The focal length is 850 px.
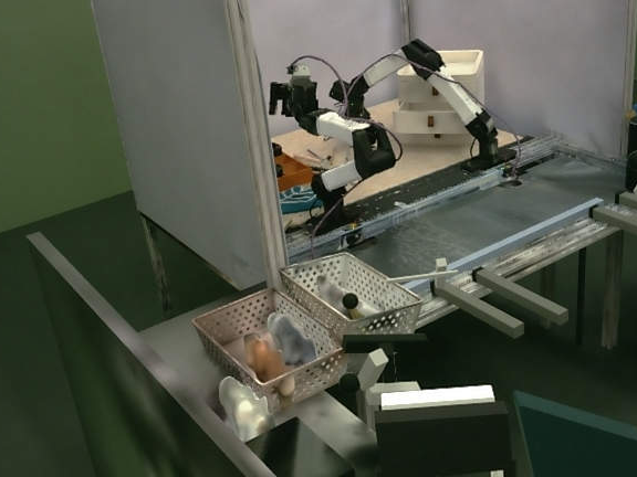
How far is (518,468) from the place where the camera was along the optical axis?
258.0 centimetres

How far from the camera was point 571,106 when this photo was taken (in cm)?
281.5

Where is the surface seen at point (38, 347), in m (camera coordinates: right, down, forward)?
(-1.152, 0.448, 3.507)

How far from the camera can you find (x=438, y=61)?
8.948 feet

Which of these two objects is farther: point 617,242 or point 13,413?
point 13,413

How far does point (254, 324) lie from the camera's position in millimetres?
2008

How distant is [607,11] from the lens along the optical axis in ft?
8.411

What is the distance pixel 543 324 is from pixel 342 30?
1366 millimetres

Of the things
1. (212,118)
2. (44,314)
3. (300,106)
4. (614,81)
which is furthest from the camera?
(44,314)

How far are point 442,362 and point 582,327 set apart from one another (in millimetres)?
520

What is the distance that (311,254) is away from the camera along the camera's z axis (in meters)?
2.374

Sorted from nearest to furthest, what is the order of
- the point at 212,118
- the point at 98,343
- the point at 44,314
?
the point at 98,343, the point at 212,118, the point at 44,314

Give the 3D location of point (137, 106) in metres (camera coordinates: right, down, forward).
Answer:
(-0.563, -0.412, 2.656)

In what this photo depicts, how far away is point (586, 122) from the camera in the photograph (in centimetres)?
278.1

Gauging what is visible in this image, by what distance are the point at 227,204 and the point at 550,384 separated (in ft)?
4.442

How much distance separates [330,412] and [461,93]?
135.7 centimetres

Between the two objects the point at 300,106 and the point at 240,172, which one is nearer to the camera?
the point at 240,172

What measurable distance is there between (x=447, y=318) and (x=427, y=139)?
2.571 ft

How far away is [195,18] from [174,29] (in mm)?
162

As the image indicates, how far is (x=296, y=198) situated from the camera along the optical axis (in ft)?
8.588

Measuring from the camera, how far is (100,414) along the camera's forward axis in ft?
5.926

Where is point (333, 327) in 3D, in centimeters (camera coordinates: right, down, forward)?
(3.3, 19.7, 188.1)

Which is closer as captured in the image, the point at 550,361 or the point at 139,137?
the point at 139,137
